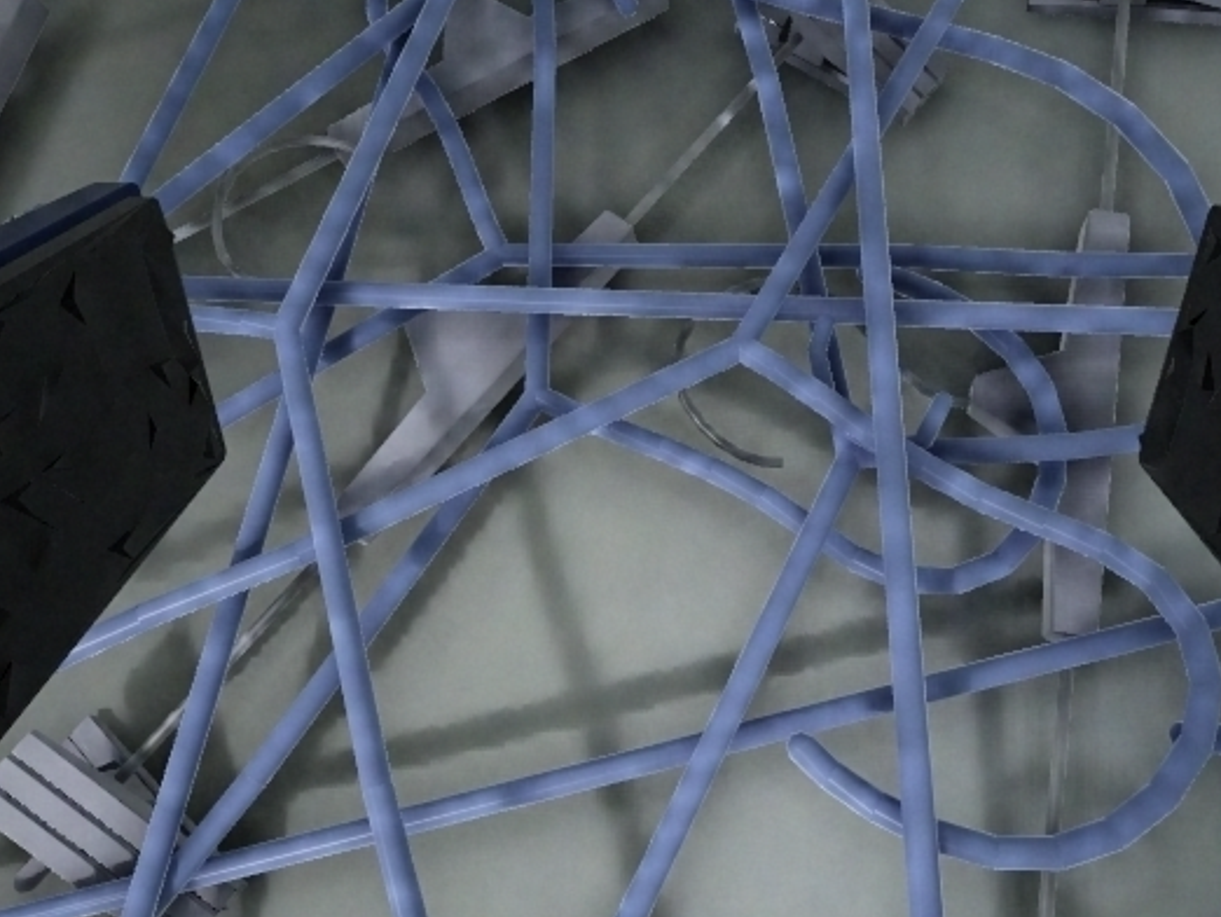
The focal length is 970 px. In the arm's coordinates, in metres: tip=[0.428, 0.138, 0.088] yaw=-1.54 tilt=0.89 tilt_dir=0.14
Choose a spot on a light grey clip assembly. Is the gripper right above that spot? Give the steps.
Light grey clip assembly: pixel (64, 826)
Spot straight below the gripper: (758, 618)
Offset right in the image ≈ -0.140 m
Offset up in the image ≈ -0.043 m
Image right, in the arm's axes = (cos(yaw), sin(yaw)) = (cos(-1.54), sin(-1.54)) = (0.031, -1.000)
Image up, in the arm's axes = (-sin(yaw), cos(yaw)) = (1.000, 0.031)
Move = offset right * image right + offset up * image up = -0.140 * (0.031, -1.000) + (-0.043) * (1.000, 0.031) = (-0.047, 0.139) m
New position = tip + move = (0.428, 0.138) + (-0.047, 0.139) = (0.381, 0.277) m
Distance to move = sqrt((-0.047)^2 + 0.139^2) = 0.147 m
Lined up (within 0.02 m)? 0.147 >= 0.02, so no
